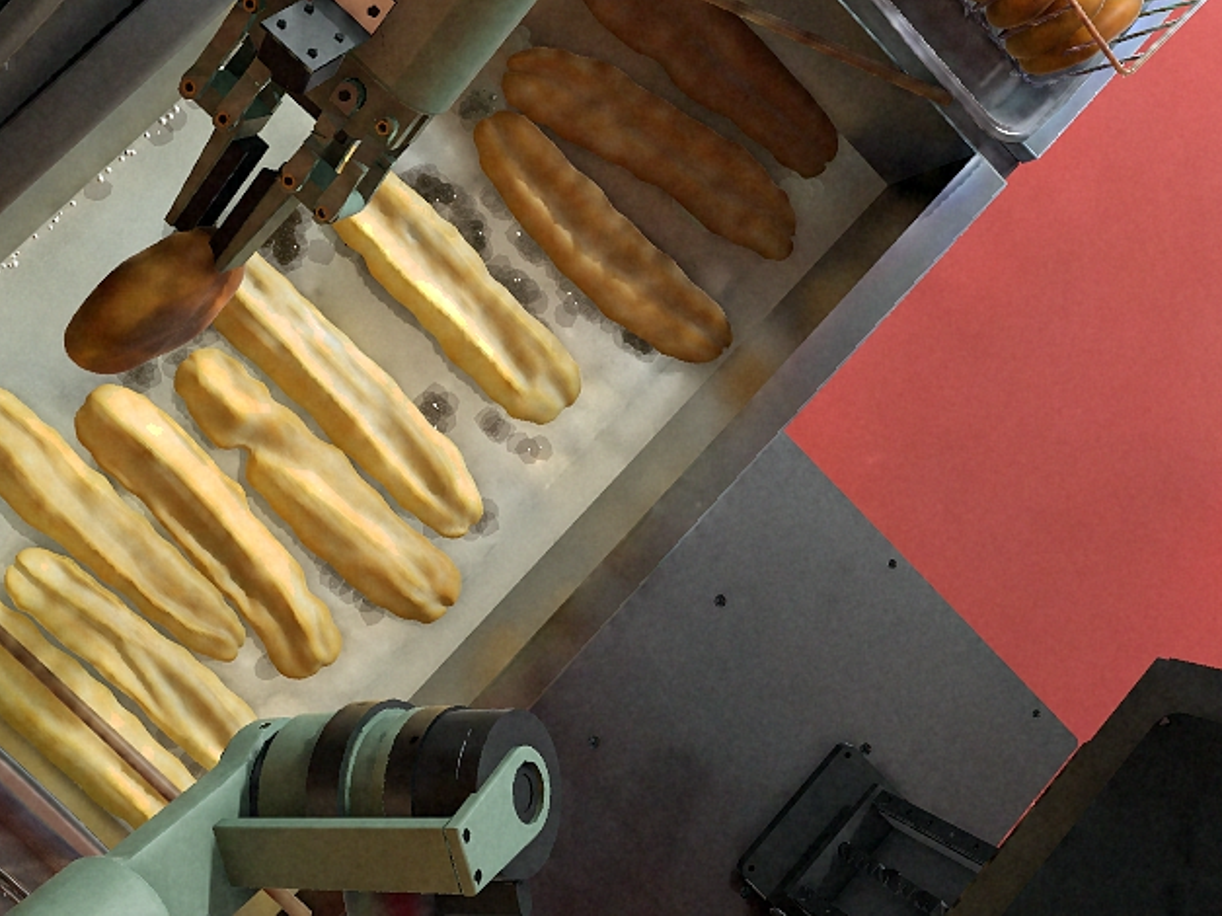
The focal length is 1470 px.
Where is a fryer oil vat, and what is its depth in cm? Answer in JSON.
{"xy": [675, 480], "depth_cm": 104.0}
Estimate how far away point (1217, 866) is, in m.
0.678
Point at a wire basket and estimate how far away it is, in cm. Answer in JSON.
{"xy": [1197, 4], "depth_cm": 96.9}
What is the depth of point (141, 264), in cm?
61.6
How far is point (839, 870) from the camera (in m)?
1.432
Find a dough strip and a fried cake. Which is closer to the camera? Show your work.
Dough strip: pixel (160, 688), depth: about 107.8 cm
Fried cake: pixel (158, 285), depth: about 61.6 cm
Depths: 61.6 < 107.8
Answer: fried cake
